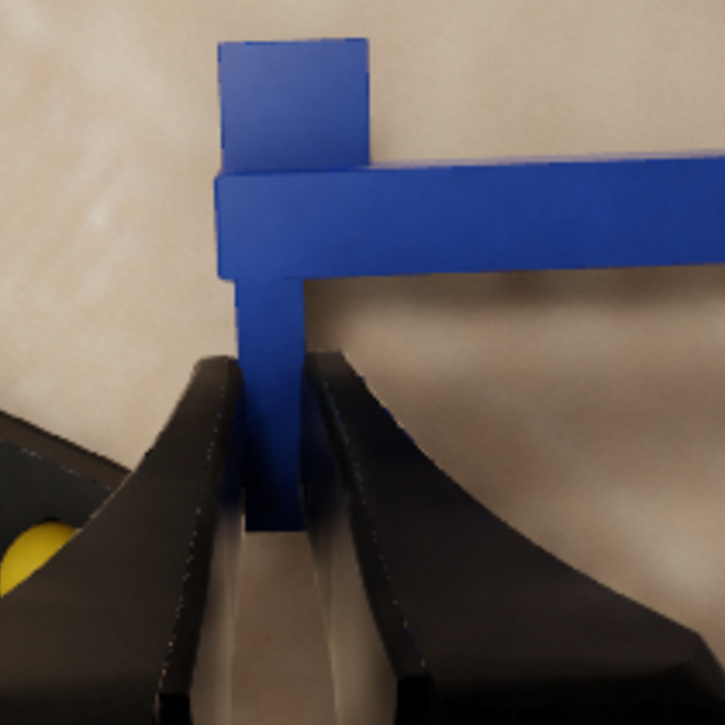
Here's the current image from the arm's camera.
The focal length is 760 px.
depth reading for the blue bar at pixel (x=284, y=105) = 105 mm
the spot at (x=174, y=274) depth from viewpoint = 150 mm
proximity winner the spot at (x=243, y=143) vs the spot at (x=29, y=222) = the spot at (x=243, y=143)
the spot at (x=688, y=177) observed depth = 112 mm
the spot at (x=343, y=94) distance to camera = 106 mm
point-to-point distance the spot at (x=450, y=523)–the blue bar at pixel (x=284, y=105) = 61 mm
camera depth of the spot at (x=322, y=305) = 156 mm
